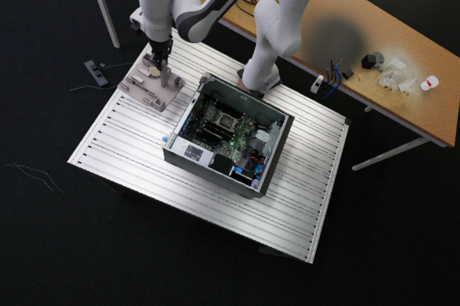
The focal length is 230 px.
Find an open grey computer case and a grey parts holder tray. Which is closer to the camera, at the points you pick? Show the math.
Open grey computer case: at (182, 144), depth ≈ 95.7 cm
Grey parts holder tray: at (163, 95), depth ≈ 105.6 cm
Comparison: 95.7 < 105.6
Answer: open grey computer case
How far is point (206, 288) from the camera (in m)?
1.72
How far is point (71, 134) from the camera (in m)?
1.75
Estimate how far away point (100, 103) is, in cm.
184.8
